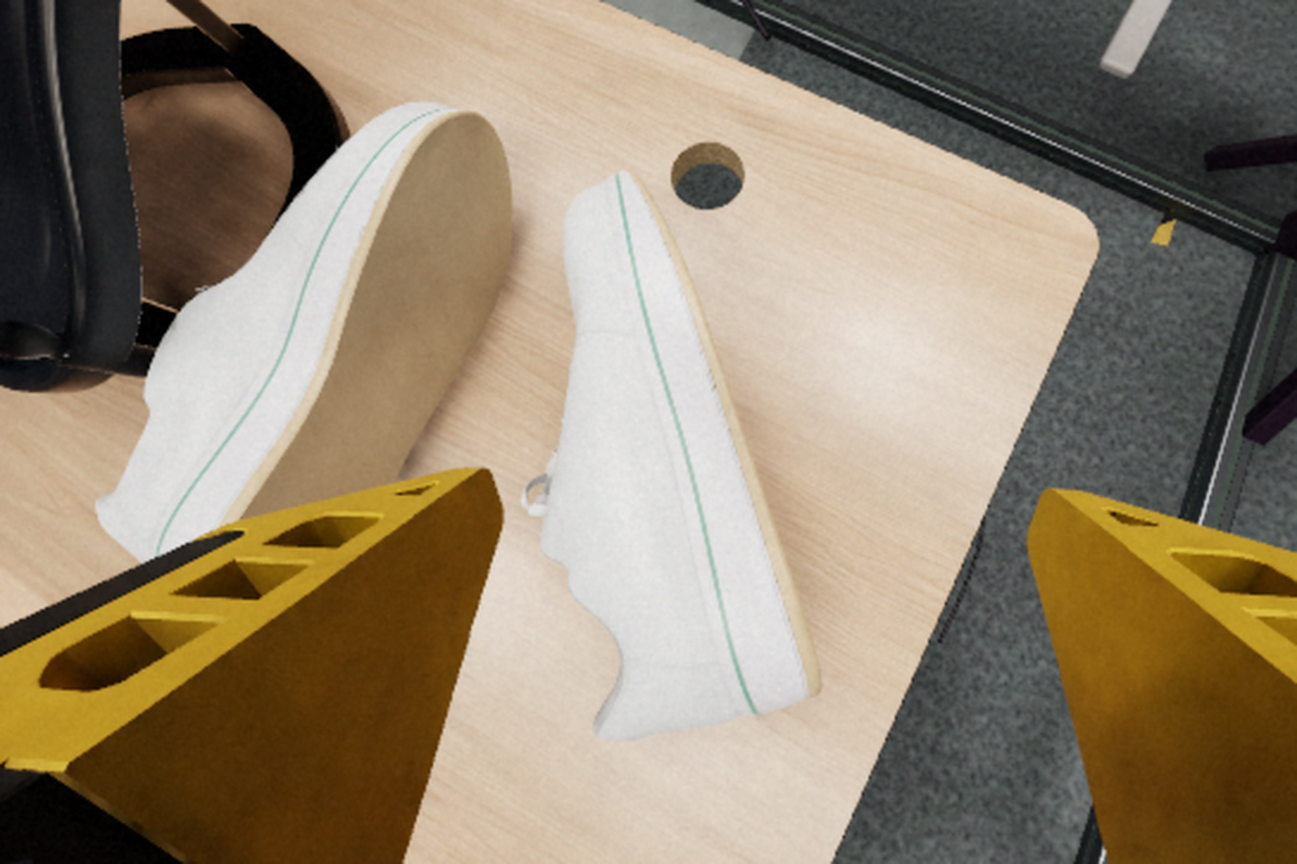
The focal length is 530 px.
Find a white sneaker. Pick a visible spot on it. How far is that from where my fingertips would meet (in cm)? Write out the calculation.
Where the fingertips would meet: at (754, 496), depth ≈ 9.6 cm
White sneaker: at (698, 627), depth ≈ 21.7 cm
Forward = object depth - fingertip depth = 21.7 - 9.6 = 12.1 cm
Right of the fingertips ≈ -1.4 cm
Down from the fingertips ≈ 8.4 cm
Straight-line distance = √(forward² + right² + down²) = √(12.1² + (-1.4)² + 8.4²) = 14.8 cm
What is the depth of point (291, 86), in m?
0.365
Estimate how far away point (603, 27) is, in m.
0.380
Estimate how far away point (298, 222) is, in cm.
25.2
